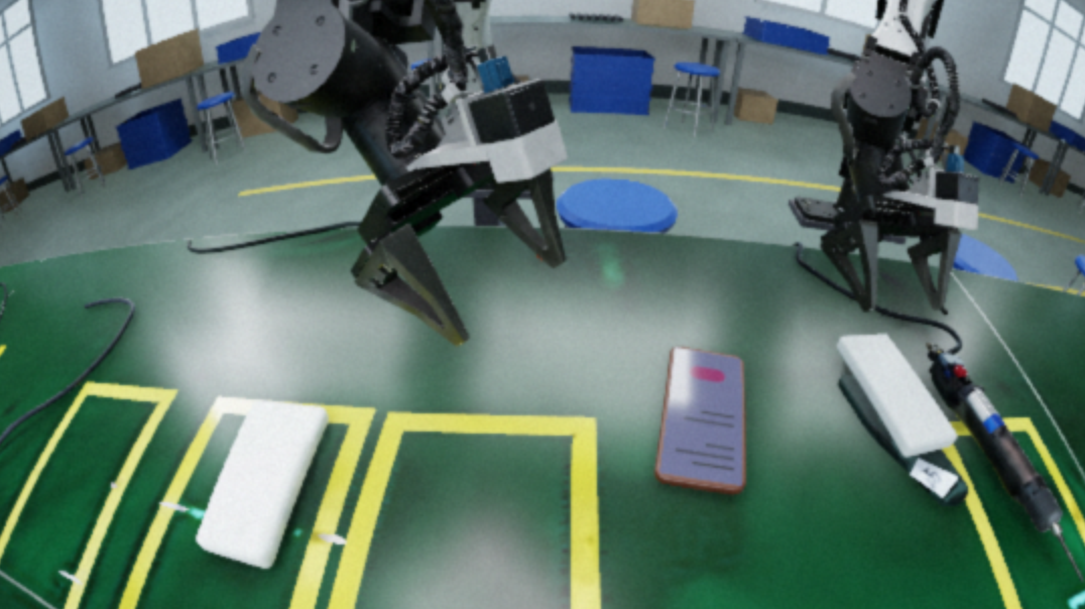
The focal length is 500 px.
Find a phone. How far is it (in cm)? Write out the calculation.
Position in the image: (716, 410)
Endpoints: (661, 414), (745, 425)
Size in the image = √((745 − 661)² + (425 − 414)²) = 85 px
Physical size ≈ 7.4 cm
Distance = focal length × physical size / size in the image = 500 × 7.4 / 85 = 43.5 cm
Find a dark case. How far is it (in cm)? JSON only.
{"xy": [950, 493], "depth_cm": 37.0}
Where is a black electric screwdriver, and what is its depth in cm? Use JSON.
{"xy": [1021, 486], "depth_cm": 34.3}
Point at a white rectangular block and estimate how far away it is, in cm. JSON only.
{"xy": [267, 454], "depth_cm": 34.5}
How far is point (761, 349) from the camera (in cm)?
50.8
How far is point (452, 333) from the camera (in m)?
0.290
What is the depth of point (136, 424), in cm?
36.3
